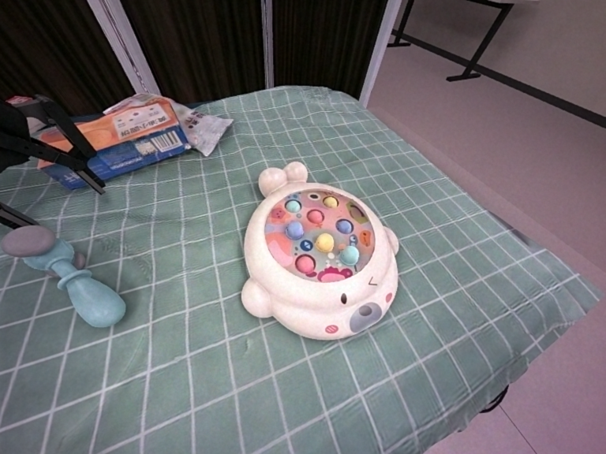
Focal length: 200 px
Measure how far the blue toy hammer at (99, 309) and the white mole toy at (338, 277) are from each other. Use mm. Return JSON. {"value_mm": 247}
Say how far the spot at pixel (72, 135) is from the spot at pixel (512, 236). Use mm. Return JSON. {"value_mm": 625}
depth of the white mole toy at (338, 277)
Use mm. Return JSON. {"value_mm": 223}
